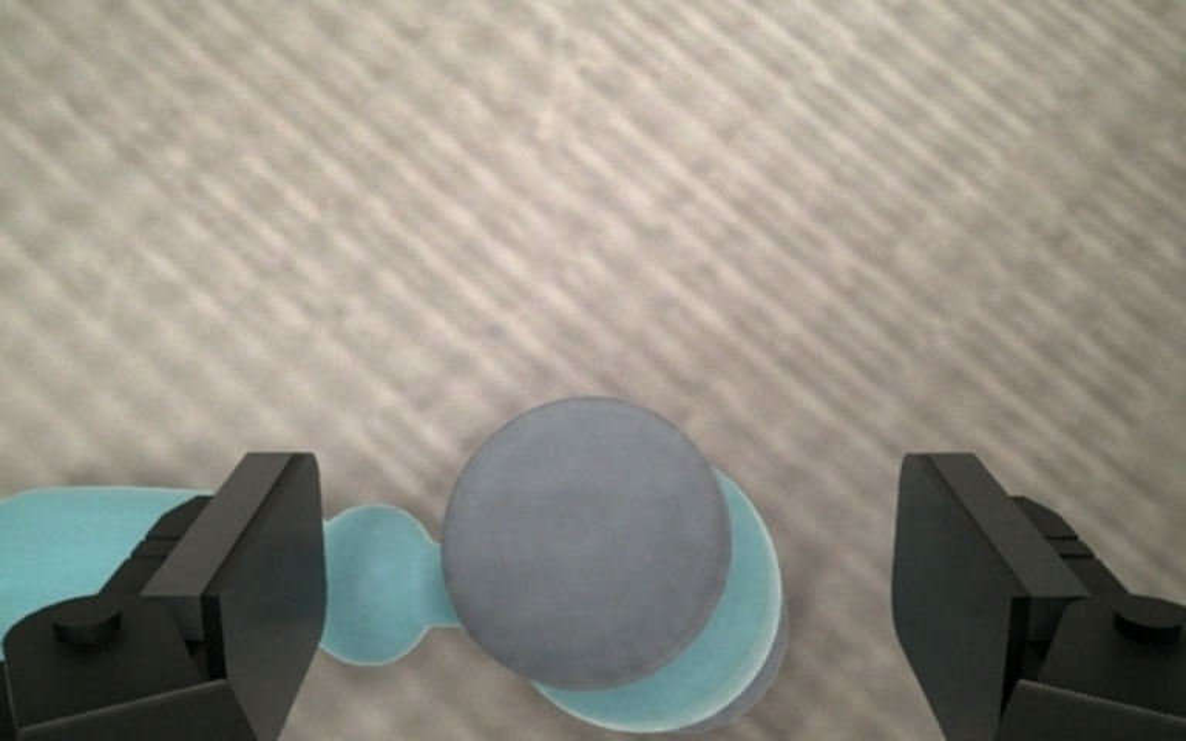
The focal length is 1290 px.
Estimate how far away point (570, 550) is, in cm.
14.3
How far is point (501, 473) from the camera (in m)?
0.149
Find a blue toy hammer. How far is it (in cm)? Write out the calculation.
Position in the image: (643, 636)
Endpoints: (529, 682), (602, 396)
Apparent size = √((602 − 529)² + (682 − 396)²) = 295 px
Actual size ≈ 3.3 cm
Depth = focal length × actual size ÷ apparent size = 1290 × 3.3 ÷ 295 = 14.4 cm
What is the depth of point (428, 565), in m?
0.179
